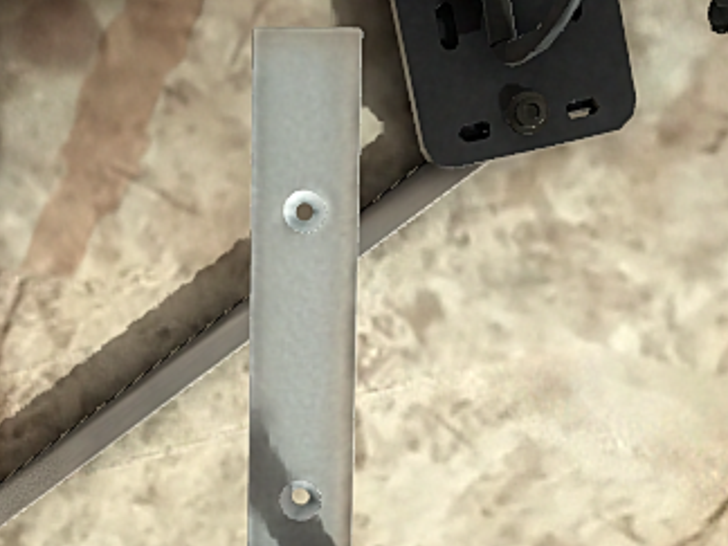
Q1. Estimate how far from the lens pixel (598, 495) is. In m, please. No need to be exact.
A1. 0.32 m

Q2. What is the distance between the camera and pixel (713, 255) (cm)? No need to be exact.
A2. 31 cm

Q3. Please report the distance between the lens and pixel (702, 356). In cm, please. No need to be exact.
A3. 31 cm

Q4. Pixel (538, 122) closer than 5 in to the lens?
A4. no

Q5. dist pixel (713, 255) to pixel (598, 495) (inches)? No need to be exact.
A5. 4 in

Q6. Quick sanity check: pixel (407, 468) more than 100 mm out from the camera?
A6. yes

